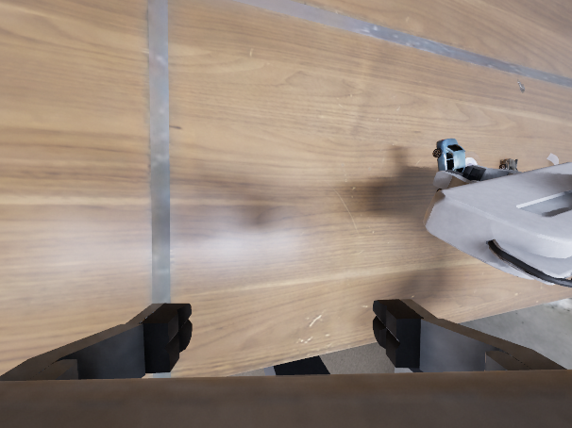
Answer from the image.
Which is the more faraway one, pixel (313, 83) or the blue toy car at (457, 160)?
pixel (313, 83)
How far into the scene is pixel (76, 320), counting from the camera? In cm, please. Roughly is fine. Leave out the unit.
20
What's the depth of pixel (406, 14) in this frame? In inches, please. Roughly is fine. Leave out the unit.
12
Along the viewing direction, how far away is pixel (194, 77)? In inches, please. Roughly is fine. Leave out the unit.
9
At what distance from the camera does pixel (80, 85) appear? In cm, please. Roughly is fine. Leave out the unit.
19
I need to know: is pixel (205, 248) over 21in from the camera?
No
